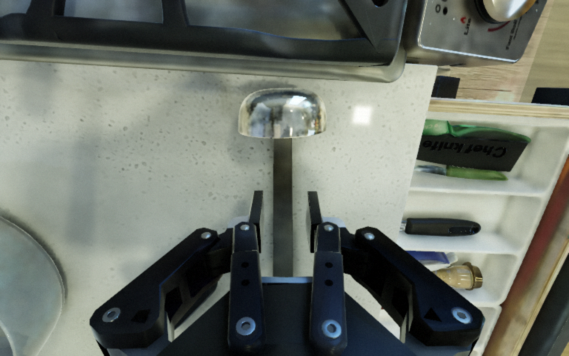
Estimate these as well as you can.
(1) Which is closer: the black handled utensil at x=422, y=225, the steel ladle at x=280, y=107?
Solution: The steel ladle
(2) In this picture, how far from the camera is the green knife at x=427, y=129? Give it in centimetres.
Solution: 35.6 cm
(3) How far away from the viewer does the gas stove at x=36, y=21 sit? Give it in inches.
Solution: 5.5 in
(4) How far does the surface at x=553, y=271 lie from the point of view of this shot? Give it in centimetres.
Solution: 34.8 cm
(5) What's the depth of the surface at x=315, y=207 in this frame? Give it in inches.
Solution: 6.2 in
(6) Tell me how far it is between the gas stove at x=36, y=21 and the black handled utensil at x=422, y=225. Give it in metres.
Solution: 0.445 m
